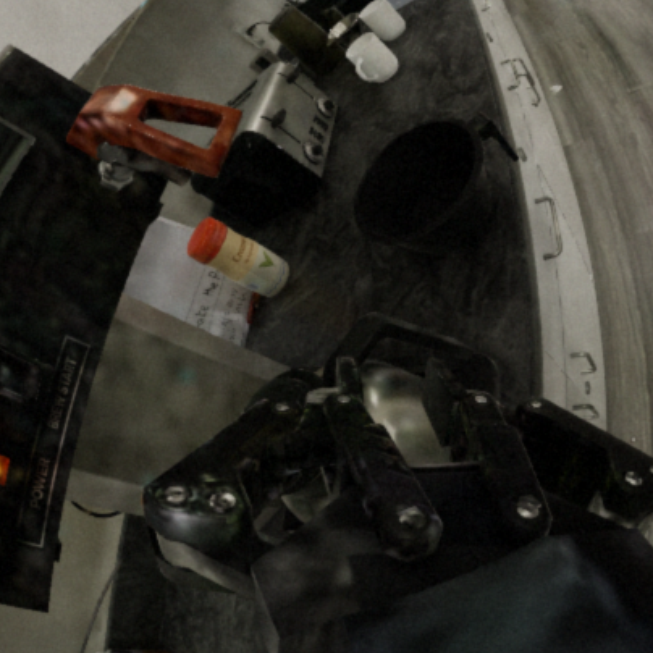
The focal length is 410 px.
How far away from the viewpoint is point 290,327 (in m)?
0.647

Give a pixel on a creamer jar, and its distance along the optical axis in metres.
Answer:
[235, 252], 0.629 metres

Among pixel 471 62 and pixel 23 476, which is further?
pixel 471 62

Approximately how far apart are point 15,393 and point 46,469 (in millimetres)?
31

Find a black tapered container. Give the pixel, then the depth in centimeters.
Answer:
(448, 186), 50.0 centimeters

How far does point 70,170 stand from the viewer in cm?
13.8

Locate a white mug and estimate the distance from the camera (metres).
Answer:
(374, 65), 0.694 metres

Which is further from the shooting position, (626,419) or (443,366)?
(626,419)

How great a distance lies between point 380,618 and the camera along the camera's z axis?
4.0 centimetres

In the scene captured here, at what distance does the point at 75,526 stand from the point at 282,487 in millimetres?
661

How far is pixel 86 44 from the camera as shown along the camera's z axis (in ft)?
1.147

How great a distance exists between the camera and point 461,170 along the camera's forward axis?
1.574 ft

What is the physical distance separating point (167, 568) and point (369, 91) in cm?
89.3

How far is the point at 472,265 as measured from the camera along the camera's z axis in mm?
443

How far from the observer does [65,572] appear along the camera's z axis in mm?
508

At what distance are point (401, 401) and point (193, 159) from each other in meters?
0.242

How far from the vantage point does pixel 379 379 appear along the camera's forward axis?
32.4 cm

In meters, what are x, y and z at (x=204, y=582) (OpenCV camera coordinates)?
(-0.027, 0.060, 0.079)

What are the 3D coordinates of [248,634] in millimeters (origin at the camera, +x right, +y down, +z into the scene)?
(-104, 434, 452)

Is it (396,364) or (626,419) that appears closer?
(396,364)
